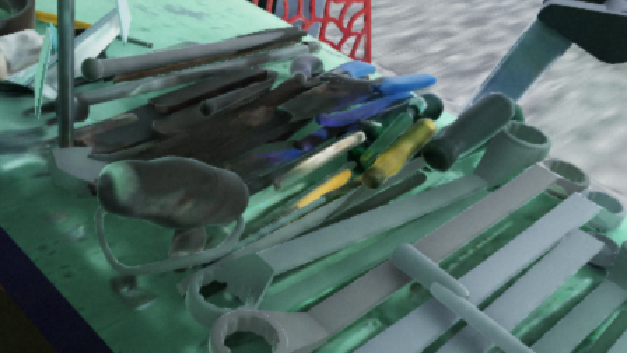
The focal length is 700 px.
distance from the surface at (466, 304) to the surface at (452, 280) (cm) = 1.7
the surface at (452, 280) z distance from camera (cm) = 42.7
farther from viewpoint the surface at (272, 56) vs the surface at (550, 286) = surface at (272, 56)
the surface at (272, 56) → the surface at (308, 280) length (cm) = 29.0
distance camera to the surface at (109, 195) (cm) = 38.5
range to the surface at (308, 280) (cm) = 43.7
